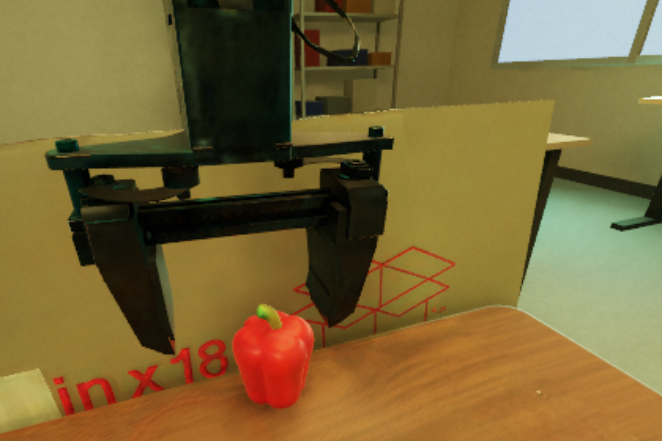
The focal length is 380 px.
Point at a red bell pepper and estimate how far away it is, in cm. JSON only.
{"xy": [275, 381], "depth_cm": 21.5}
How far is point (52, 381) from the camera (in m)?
0.234
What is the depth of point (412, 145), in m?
0.263
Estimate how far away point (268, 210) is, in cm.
11.8
